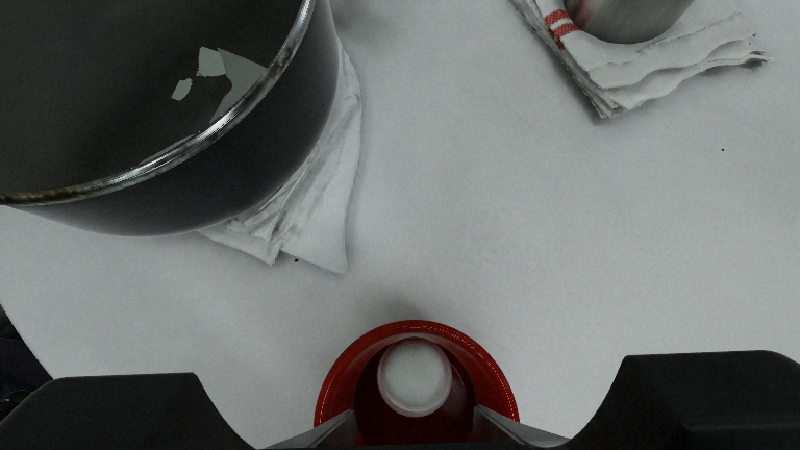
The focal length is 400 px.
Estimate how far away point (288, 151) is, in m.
0.237
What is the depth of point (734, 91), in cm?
31.1
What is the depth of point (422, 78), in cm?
32.1
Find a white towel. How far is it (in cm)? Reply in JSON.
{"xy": [704, 48], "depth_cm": 29.0}
